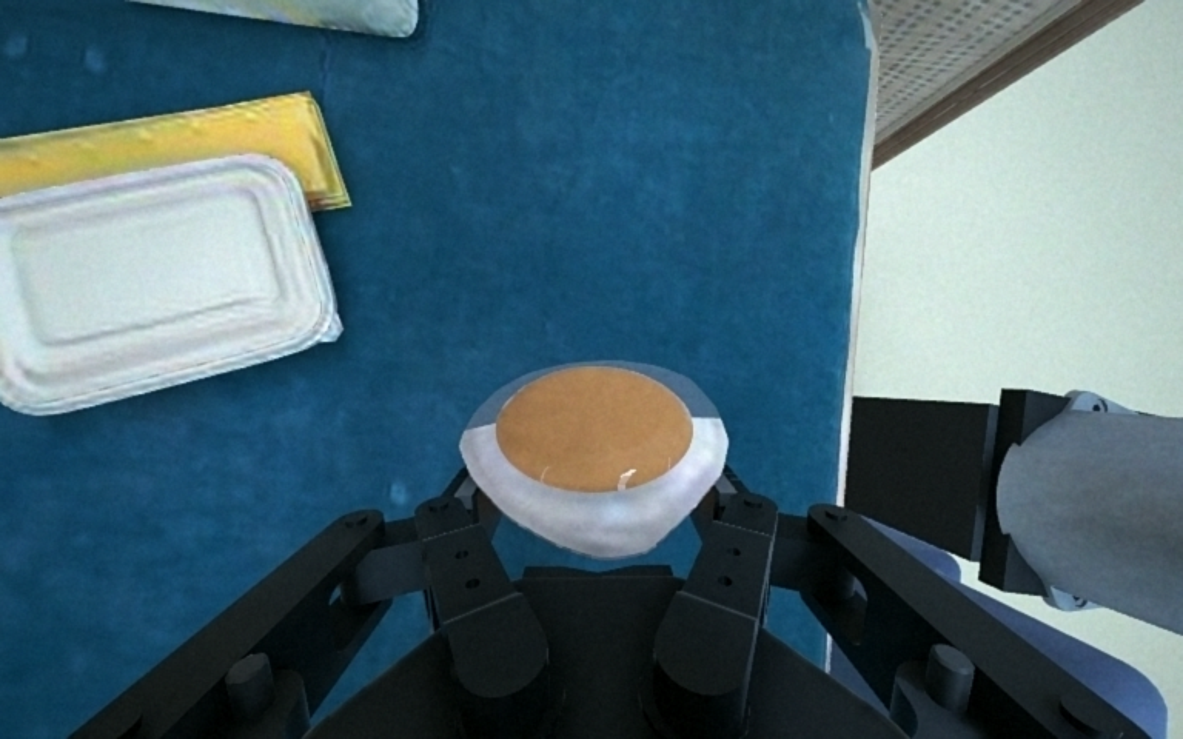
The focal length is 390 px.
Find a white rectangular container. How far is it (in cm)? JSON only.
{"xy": [96, 265], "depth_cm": 23.0}
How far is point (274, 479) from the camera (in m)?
0.266
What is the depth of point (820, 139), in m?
0.328
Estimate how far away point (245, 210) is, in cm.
24.2
